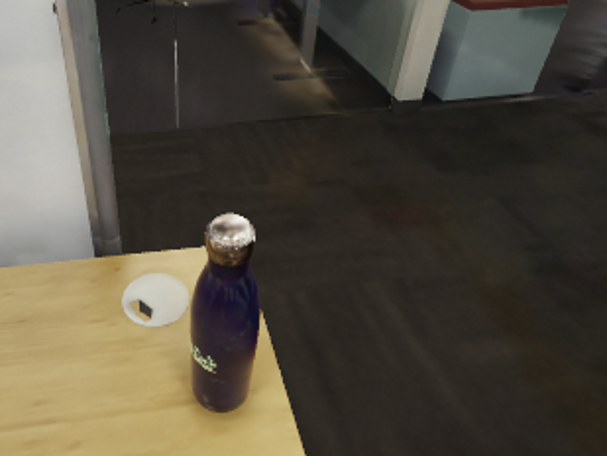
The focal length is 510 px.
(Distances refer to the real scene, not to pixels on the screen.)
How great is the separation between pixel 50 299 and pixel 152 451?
0.832ft

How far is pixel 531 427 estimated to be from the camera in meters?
1.643

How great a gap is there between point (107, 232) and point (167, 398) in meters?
0.288

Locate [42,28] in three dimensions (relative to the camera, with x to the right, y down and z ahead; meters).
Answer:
(-0.324, -0.247, 0.555)

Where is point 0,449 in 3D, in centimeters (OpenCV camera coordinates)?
(-32.5, 23.5, 52.1)

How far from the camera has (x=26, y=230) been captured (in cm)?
73.4

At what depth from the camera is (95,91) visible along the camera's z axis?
60.8cm

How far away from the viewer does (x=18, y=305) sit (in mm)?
647

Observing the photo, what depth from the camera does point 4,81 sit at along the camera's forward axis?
1.896 ft

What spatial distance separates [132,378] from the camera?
1.995 ft

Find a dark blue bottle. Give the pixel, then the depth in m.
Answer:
(226,354), 0.516 m

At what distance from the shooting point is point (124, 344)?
0.637 metres

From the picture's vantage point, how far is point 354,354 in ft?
5.619
